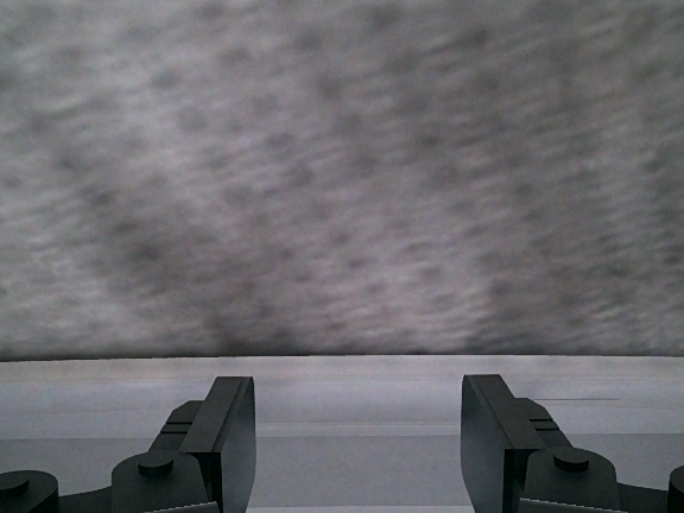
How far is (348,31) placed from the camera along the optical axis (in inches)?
4.37

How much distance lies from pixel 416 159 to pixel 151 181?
45 millimetres

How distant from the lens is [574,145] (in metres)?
0.125

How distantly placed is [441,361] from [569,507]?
0.077 m

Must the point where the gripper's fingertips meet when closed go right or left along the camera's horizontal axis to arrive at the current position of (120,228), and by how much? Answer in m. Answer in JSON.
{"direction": "left", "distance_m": 0.043}

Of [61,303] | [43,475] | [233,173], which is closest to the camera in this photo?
[43,475]

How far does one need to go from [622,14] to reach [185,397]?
4.42 inches

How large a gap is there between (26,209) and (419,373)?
8.3 cm

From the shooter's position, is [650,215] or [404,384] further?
[404,384]

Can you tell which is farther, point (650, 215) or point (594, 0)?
point (650, 215)

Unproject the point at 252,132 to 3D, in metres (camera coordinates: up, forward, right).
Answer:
(0.020, 0.124, -0.014)

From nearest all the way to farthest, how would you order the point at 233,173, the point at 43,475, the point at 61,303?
the point at 43,475
the point at 233,173
the point at 61,303

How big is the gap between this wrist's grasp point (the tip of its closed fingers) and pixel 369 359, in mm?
19

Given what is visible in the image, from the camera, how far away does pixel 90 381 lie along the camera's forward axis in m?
0.161

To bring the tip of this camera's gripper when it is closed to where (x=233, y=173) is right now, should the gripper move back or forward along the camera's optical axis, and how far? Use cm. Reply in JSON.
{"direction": "back", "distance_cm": 1.9}

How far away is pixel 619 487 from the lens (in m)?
0.112

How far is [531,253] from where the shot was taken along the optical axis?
14.3 cm

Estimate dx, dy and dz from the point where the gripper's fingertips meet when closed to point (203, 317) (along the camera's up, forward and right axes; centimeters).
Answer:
(2.2, 0.9, -3.2)

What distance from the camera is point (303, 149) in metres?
0.126

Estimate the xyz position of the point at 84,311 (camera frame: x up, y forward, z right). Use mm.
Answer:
(-11, 157, -52)

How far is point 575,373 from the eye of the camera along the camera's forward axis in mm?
161

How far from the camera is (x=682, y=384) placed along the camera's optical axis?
6.35 inches

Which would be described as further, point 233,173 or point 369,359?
point 369,359

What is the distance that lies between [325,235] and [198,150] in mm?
28

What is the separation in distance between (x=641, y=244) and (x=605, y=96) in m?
0.035

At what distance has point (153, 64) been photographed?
4.54 inches

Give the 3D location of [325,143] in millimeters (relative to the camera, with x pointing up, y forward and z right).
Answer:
(19, 125, -3)
